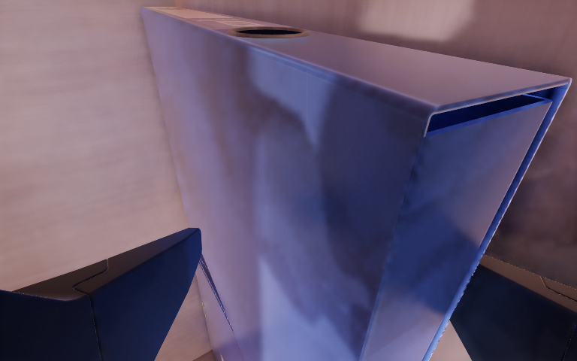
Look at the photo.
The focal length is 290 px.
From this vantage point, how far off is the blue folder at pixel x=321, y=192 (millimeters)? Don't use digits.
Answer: Sixty-two millimetres
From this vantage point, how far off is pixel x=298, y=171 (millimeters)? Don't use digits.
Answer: Seventy millimetres
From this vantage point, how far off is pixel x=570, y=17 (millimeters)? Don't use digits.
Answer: Sixty-seven millimetres
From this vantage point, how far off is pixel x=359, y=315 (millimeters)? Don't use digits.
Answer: Sixty-one millimetres
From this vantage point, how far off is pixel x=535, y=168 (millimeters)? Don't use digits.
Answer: Eighty-one millimetres
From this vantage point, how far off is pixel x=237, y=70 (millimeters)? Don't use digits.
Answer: Eighty-nine millimetres
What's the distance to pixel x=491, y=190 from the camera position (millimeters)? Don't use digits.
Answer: Fifty-eight millimetres
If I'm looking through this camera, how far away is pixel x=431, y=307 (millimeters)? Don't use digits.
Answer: Seventy-five millimetres
